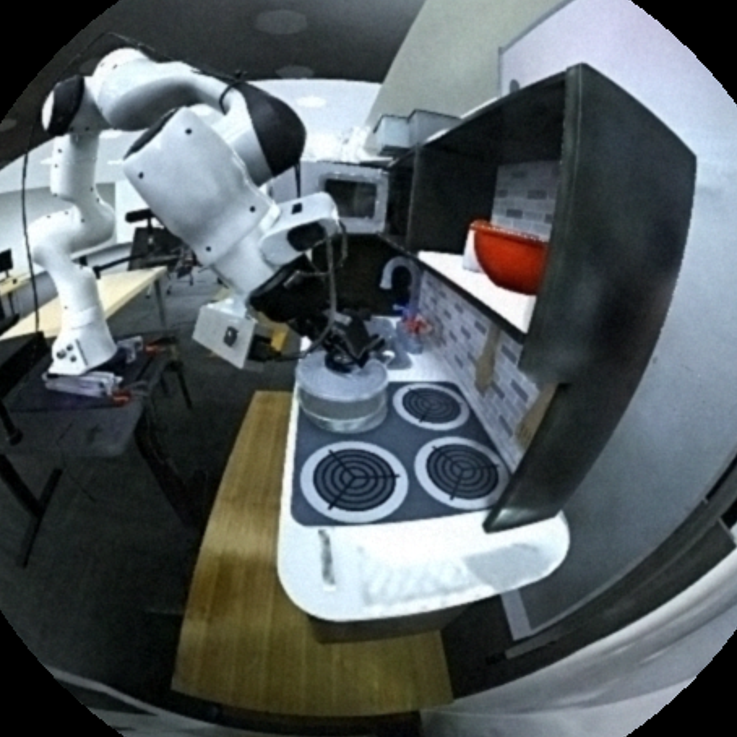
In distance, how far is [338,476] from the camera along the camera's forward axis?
320mm

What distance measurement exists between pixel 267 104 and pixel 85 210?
1.814 ft

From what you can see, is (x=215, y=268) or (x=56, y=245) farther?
(x=56, y=245)

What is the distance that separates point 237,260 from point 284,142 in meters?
0.139

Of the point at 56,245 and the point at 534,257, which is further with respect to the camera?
the point at 56,245

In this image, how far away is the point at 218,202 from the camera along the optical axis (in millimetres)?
192

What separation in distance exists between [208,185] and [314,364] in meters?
0.267

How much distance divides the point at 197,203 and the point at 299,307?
5.56 inches

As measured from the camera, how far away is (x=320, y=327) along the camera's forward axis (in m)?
0.331

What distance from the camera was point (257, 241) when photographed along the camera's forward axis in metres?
0.228

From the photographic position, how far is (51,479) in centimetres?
92.4

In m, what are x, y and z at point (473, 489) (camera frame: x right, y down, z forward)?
(0.116, 0.135, 0.312)

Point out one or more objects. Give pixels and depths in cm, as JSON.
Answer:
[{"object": "faucet", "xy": [401, 260], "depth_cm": 58.0}, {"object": "wooden spoon", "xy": [481, 383], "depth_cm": 43.7}]

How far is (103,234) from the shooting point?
0.489 metres

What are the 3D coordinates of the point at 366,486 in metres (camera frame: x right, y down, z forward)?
(-0.003, 0.125, 0.311)

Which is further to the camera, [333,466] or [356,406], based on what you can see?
[356,406]

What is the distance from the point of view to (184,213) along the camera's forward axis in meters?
0.185

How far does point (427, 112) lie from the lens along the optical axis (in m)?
0.320
